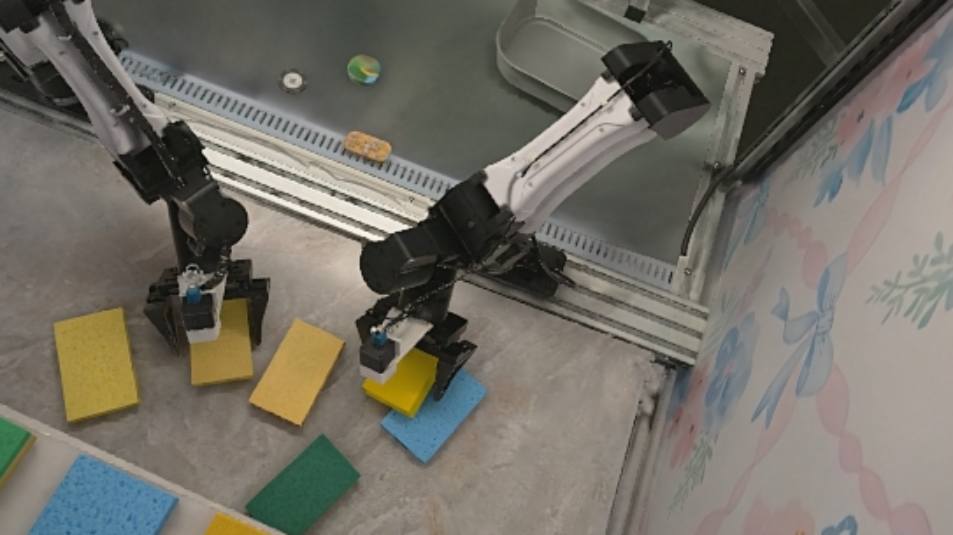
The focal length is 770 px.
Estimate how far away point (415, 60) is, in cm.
114.8
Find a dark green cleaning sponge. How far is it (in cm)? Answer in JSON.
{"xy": [283, 511], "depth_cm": 87.6}
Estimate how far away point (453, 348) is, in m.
0.898
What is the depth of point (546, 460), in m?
0.969
